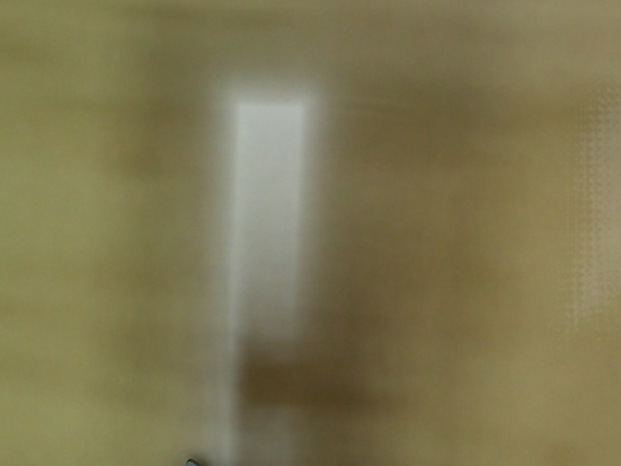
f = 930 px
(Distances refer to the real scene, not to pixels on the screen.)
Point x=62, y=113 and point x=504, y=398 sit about 64 mm from each other.
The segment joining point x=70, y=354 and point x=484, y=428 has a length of 51 mm.
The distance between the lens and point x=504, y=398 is 112 mm.
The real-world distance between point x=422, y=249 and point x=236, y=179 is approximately 24 mm.
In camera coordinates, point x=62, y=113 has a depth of 112 mm.
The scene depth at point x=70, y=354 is 111 mm.
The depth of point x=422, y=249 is 113 mm.
